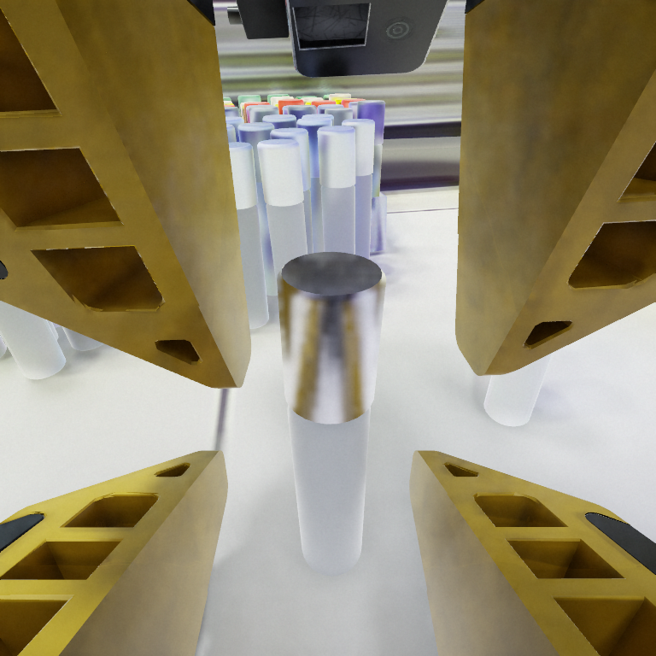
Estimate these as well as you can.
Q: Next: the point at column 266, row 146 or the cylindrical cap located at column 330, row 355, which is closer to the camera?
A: cylindrical cap located at column 330, row 355
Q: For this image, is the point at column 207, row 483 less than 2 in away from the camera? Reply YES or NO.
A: NO
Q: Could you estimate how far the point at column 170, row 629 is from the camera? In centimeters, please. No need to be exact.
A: 6
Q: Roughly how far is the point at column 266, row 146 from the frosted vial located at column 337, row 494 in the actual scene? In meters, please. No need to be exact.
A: 0.12
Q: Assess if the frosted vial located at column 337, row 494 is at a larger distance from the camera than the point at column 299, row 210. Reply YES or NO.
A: NO
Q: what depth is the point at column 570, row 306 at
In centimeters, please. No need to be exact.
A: 5
